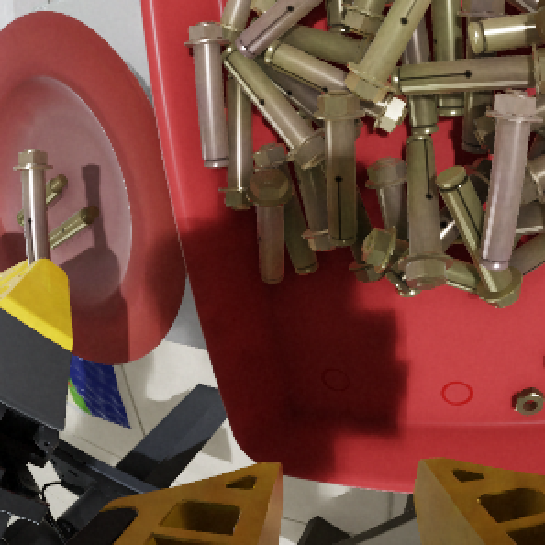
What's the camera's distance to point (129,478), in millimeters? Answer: 419 millimeters.
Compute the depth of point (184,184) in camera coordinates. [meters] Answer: 0.186 meters.
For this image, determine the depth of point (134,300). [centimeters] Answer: 24.4 centimeters.
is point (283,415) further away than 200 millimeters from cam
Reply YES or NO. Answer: YES.
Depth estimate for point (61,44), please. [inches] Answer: 7.8 inches.
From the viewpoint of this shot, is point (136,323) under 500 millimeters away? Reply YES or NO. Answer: YES.
